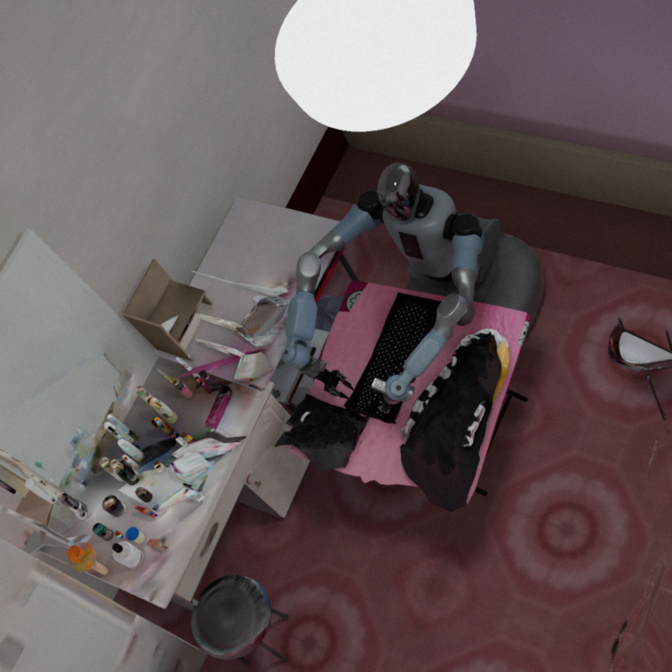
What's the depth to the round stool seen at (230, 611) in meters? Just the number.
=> 4.67
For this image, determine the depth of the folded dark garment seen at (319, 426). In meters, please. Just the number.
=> 4.71
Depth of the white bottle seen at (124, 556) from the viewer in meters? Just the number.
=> 4.52
